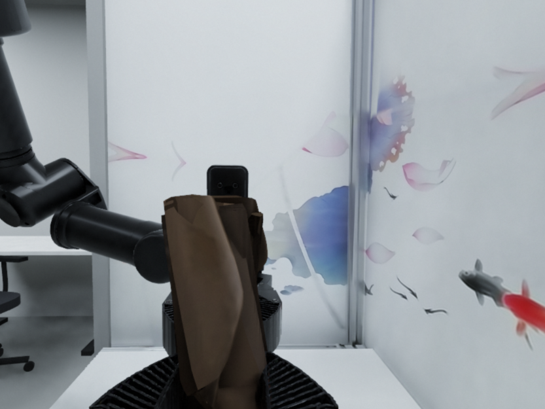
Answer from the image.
* **the brown cloth @ (218, 266) depth (from camera) (centimeters):** 13
* **camera-to-point (99, 349) distance (centimeters):** 83
* **point (534, 336) depth estimate (centimeters):** 38
* **point (108, 29) depth value (centimeters):** 81
* **camera range to point (51, 196) (centimeters):** 48
* **point (360, 57) distance from viewpoint (centimeters):** 85
